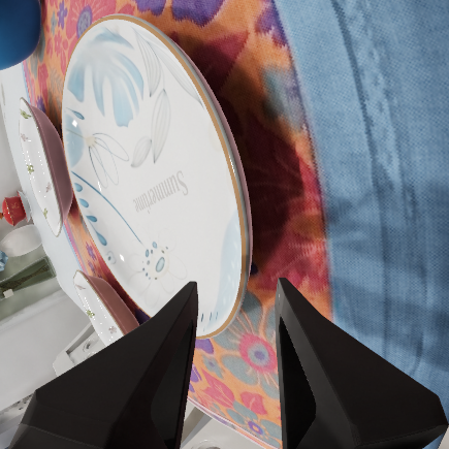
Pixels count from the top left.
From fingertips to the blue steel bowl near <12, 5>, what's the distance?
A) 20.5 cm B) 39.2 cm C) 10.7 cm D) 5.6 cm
B)
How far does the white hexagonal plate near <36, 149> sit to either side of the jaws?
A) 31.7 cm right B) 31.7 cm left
B)
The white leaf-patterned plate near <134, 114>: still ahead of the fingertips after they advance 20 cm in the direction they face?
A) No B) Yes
A)
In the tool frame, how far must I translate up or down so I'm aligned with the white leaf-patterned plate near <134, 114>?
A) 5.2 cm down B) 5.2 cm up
B)
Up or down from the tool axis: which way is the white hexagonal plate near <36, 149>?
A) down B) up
A)
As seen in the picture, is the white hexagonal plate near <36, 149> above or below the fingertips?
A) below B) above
B)
